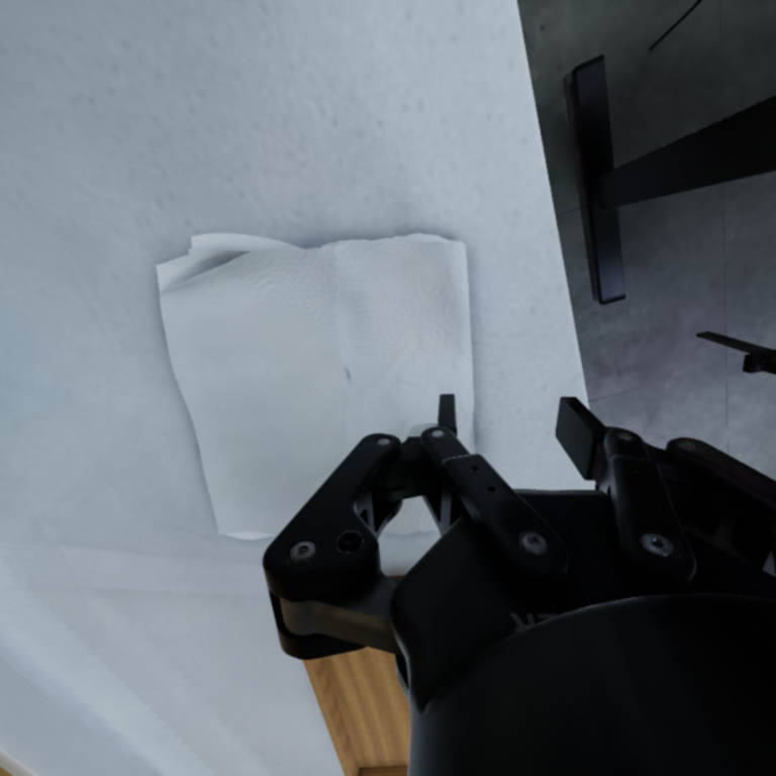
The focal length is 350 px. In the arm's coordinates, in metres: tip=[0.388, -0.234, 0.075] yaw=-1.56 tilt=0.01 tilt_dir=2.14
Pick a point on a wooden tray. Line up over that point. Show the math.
Wooden tray: pixel (325, 692)
Going straight down, the gripper lands at: (486, 364)
Offset right in the picture ≈ -0.142 m
Offset up in the picture ≈ -0.328 m
Picture right, in the arm's axes = (cos(yaw), sin(yaw)) = (cos(-1.56), sin(-1.56)) = (0.011, -1.000)
Picture up, in the arm's axes = (-sin(yaw), cos(yaw)) = (1.000, 0.011)
Move = offset right × picture right + offset up × picture up = -0.142 × (0.011, -1.000) + (-0.328) × (1.000, 0.011) = (-0.330, 0.138) m
New position = tip + move = (0.388, -0.234) + (-0.330, 0.138) = (0.058, -0.096) m
Distance to move = √((-0.330)² + 0.138²) = 0.358 m
Lined up before the move (within 0.02 m)? 0.358 ≥ 0.02, so no
